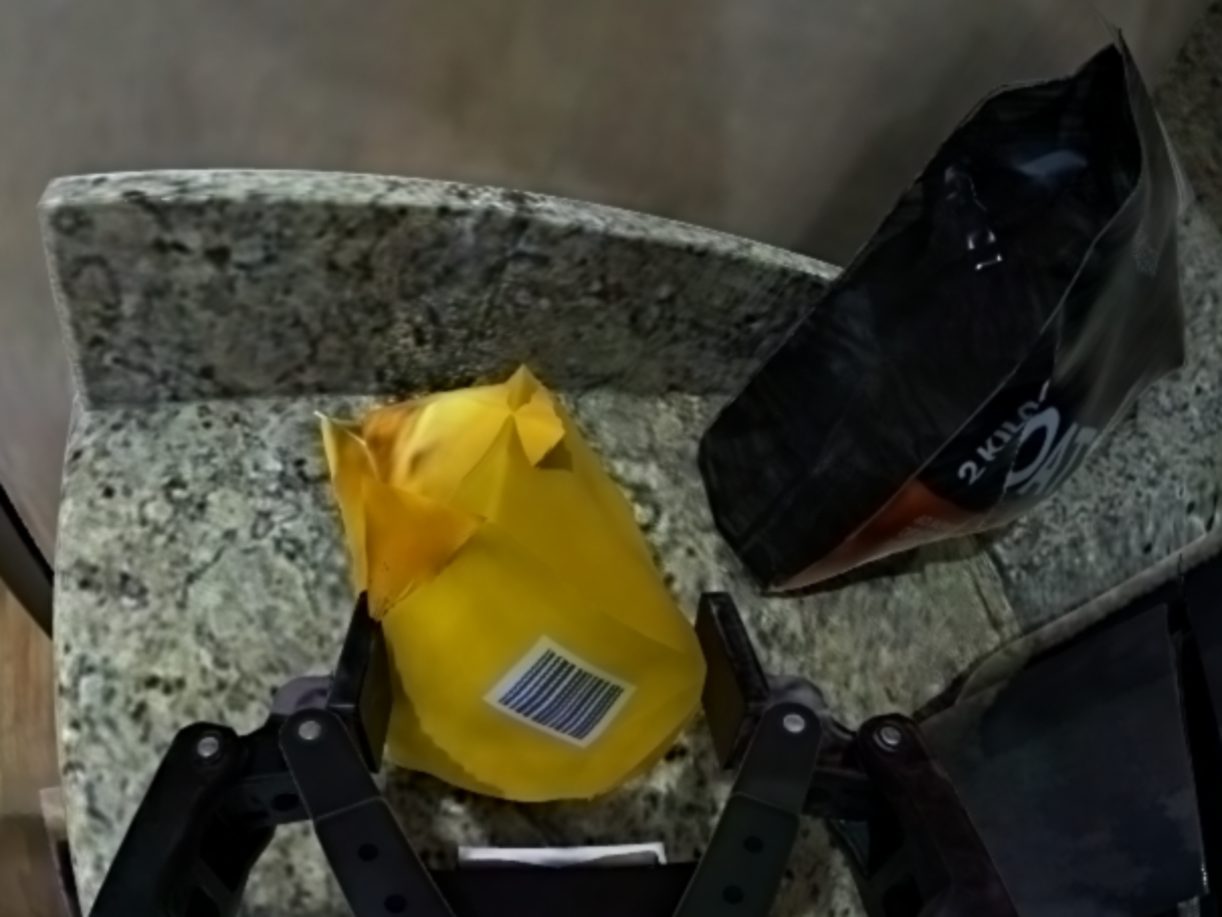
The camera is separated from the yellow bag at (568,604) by 4.4 inches.
